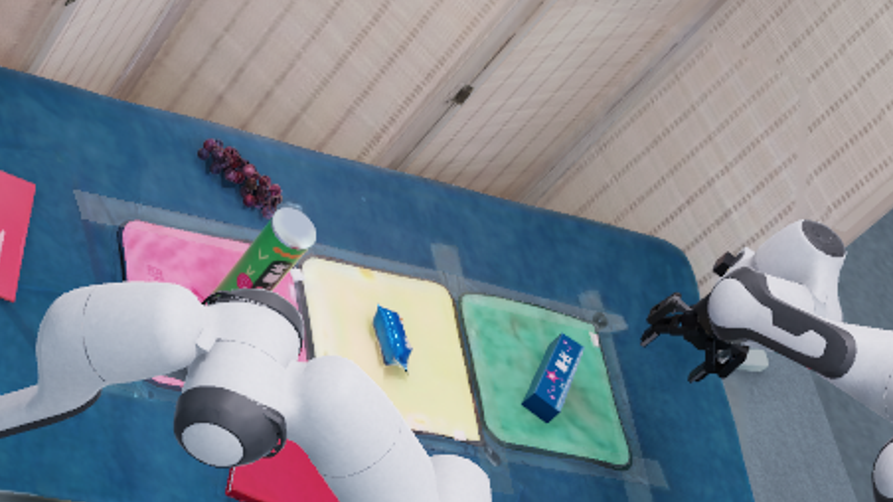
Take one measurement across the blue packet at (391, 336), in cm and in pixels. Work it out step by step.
Physical size ≈ 9.9 cm
Edge pixels: (382, 306), (401, 369)
Size in the image = √((401 - 382)² + (369 - 306)²) = 66 px
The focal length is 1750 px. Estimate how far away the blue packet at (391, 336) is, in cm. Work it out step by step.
Distance = focal length · physical size / size in the image = 1750 · 9.9 / 66 = 262.5 cm
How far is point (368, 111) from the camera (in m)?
3.03
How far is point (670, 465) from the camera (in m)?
2.83
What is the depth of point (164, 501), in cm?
233.2
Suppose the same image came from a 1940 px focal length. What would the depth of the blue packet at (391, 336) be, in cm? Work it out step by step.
Distance = focal length · physical size / size in the image = 1940 · 9.9 / 66 = 291.0 cm
